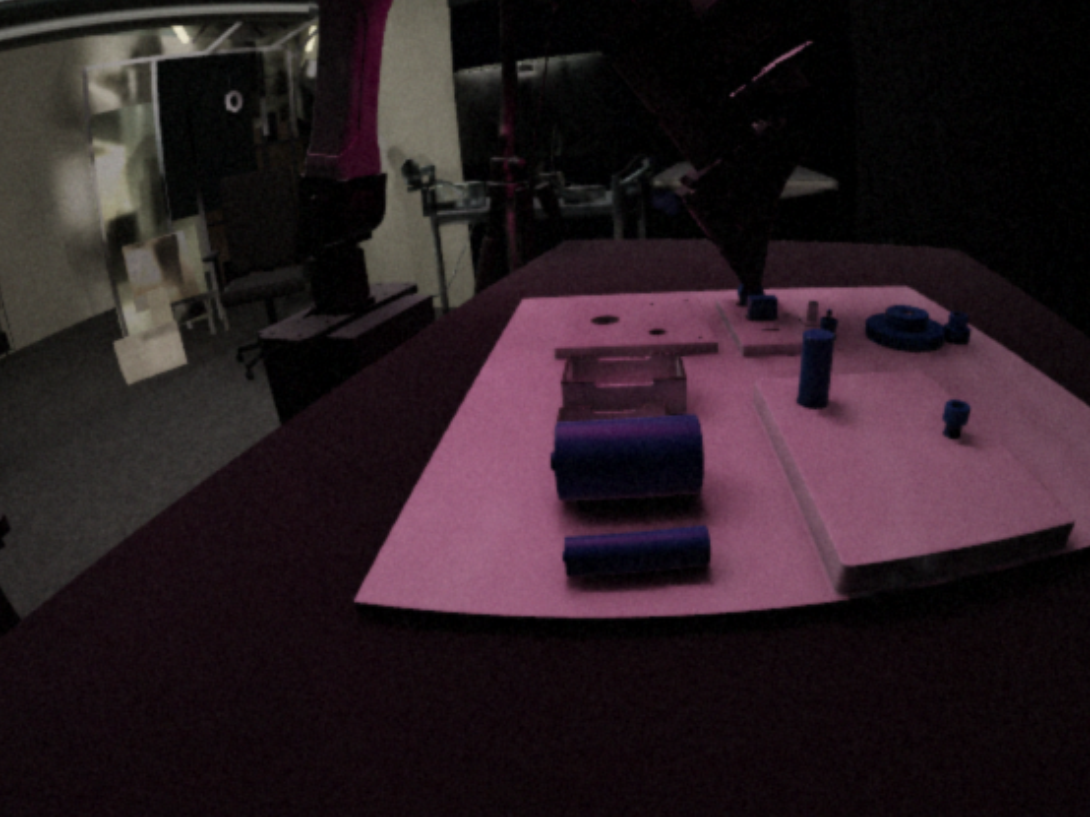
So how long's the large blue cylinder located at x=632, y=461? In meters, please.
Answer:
0.059
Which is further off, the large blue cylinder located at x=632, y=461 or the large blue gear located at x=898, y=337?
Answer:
large blue gear
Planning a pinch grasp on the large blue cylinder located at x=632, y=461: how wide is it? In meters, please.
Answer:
0.031
